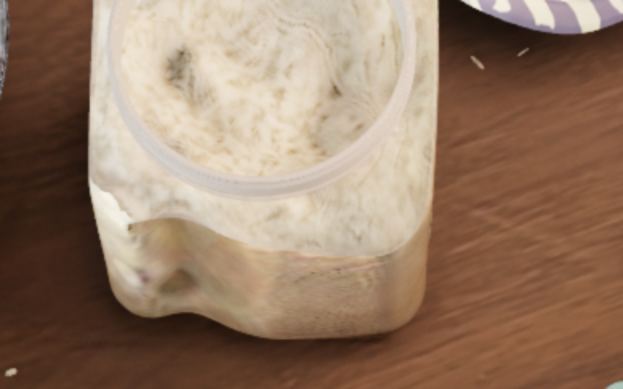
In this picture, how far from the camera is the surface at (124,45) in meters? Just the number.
1.10

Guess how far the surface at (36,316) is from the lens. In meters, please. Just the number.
1.20

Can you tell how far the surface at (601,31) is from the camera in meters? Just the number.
1.23

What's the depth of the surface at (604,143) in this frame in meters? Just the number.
1.22

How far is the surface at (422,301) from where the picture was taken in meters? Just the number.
1.20

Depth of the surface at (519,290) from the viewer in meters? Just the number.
1.20

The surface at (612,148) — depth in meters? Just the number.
1.22

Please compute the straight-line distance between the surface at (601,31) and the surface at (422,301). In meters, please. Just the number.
0.11

